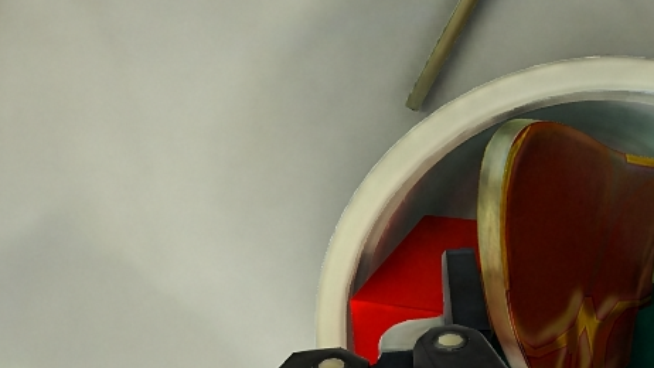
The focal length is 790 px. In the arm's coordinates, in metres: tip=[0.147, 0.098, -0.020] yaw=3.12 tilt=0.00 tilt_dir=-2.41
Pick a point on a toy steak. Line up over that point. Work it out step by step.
Toy steak: at (569, 337)
Spot straight below the gripper: (538, 214)
Offset right in the picture ≈ 0.010 m
Offset up in the picture ≈ -0.038 m
Picture right, in the arm's axes = (cos(yaw), sin(yaw)) = (cos(3.12), sin(3.12)) = (-1.000, 0.022)
Picture up, in the arm's axes = (-sin(yaw), cos(yaw)) = (-0.022, -1.000)
Move = offset right · picture right + offset up · picture up = 0.010 · (-1.000, 0.022) + (-0.038) · (-0.022, -1.000) = (-0.009, 0.038) m
Target = tip + move = (0.147, 0.098) + (-0.009, 0.038) = (0.138, 0.136) m
Distance to move = √((-0.009)² + 0.038²) = 0.039 m
Lined up before the move (within 0.02 m)? 0.039 ≥ 0.02, so no
